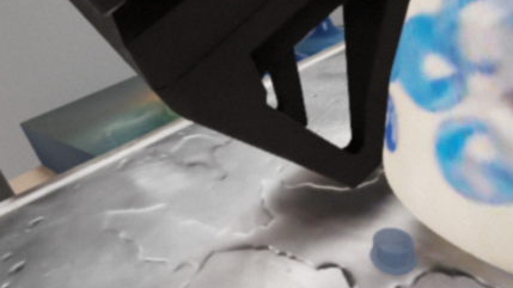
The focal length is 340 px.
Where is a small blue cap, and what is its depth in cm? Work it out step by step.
Location: (401, 247)
Endpoints: (393, 228), (393, 274)
Span in pixels = 274 − 228 = 46 px
Physical span ≈ 2.4 cm
Distance = focal length × physical span / span in pixels = 340 × 2.4 / 46 = 17.7 cm
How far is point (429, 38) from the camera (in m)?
0.145
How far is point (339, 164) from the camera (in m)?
0.104
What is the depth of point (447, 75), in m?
0.143
